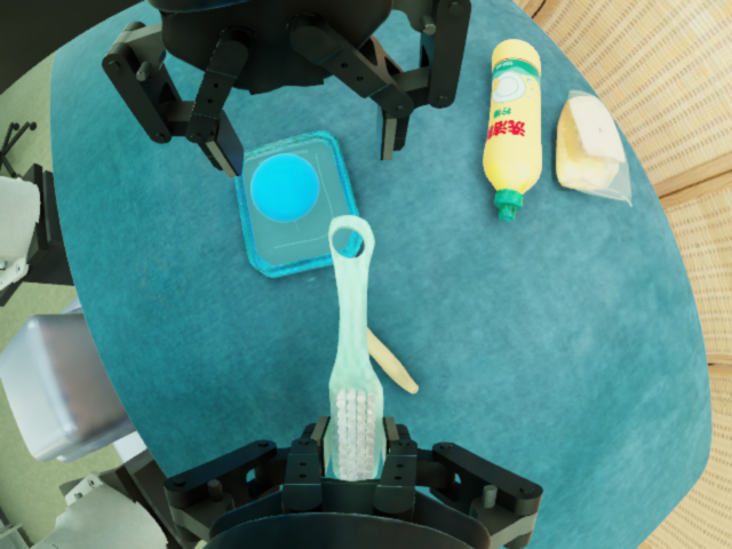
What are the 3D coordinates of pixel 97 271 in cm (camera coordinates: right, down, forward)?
(-34.0, -0.4, 30.2)

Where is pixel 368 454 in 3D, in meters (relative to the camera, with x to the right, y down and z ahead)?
(0.002, 0.098, 0.154)

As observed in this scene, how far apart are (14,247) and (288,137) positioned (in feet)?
1.481

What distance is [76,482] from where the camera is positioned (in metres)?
0.258

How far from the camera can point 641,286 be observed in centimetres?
30.0

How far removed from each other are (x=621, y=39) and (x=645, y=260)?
376 millimetres

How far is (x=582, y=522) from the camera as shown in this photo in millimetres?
274

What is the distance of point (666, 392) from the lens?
28.8 centimetres

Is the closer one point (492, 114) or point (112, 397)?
point (492, 114)

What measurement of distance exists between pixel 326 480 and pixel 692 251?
727 millimetres

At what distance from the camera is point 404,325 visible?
297 mm

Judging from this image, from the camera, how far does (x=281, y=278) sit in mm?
301

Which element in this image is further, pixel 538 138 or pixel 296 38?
pixel 538 138

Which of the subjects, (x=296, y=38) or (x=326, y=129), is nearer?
(x=296, y=38)

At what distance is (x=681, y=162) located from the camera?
33.1 cm

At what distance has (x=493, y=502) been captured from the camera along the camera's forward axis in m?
0.084

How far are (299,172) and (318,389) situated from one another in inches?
7.90
